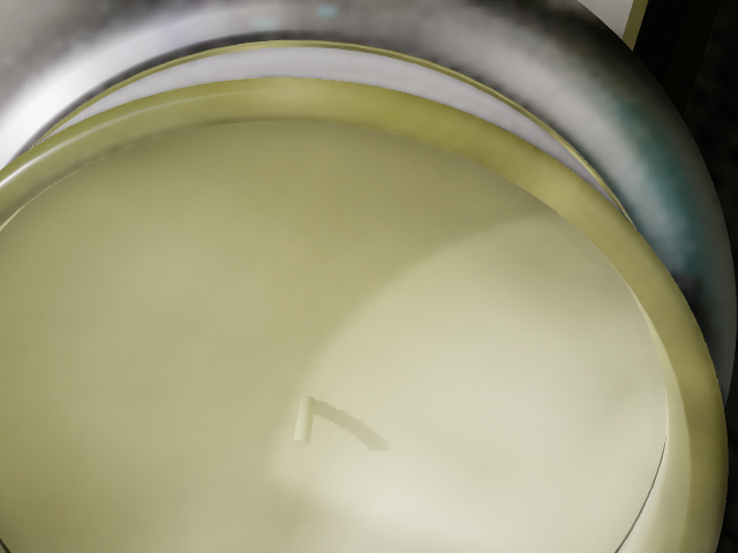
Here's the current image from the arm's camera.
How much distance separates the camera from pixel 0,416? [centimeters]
8.4
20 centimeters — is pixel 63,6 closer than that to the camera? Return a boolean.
true
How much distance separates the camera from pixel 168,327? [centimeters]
8.2
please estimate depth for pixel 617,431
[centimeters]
8.4
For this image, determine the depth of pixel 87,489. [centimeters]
8.7
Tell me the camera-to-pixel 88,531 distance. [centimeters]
8.8
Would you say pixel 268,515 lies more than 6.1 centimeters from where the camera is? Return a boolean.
true
